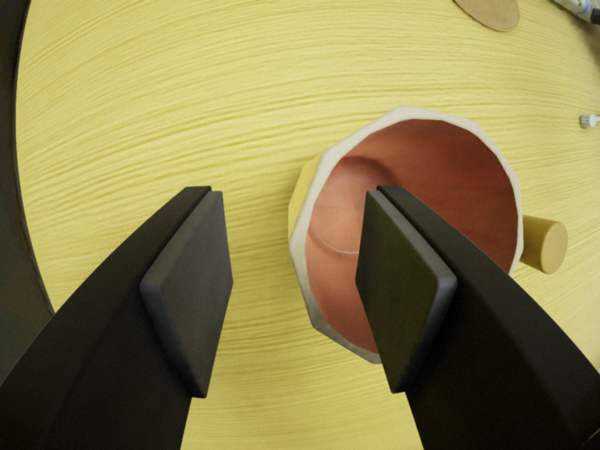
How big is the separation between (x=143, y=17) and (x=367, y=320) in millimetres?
243

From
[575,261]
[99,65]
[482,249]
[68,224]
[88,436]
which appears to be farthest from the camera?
[575,261]

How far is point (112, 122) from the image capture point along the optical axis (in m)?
0.152

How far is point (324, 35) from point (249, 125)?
3.16 inches

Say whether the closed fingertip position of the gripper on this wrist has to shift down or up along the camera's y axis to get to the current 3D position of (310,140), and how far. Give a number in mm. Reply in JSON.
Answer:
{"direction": "up", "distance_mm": 56}

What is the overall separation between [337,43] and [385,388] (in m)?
0.271

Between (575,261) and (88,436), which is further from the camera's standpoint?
(575,261)

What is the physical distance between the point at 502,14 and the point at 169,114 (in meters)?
0.291

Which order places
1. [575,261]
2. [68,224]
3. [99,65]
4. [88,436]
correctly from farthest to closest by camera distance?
[575,261], [68,224], [99,65], [88,436]

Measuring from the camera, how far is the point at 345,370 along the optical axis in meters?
0.192

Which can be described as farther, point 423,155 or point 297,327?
point 297,327

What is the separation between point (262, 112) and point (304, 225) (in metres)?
0.116

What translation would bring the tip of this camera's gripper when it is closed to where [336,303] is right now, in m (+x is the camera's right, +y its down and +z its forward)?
(0.015, 0.025, 0.030)

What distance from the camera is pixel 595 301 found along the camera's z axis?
0.207 m

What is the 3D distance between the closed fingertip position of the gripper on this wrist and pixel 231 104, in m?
0.125

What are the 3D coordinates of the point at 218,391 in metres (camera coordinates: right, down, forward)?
(-0.069, 0.140, 0.193)

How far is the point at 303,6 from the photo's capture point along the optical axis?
144mm

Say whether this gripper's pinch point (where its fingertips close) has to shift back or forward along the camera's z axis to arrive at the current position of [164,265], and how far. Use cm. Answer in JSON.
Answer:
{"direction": "back", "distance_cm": 3.5}

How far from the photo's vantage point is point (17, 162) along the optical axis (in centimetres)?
14.9

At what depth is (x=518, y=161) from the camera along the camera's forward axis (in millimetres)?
169

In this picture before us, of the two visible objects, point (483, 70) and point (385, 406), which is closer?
point (483, 70)

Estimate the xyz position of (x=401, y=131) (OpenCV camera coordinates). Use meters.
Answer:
(0.033, -0.031, 0.082)

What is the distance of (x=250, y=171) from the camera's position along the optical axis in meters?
0.163

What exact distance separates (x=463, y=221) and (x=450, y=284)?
91 millimetres

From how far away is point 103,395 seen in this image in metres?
0.018

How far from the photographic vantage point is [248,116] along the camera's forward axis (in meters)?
0.157

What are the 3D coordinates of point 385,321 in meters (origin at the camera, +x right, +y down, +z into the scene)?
(0.016, 0.018, 0.048)
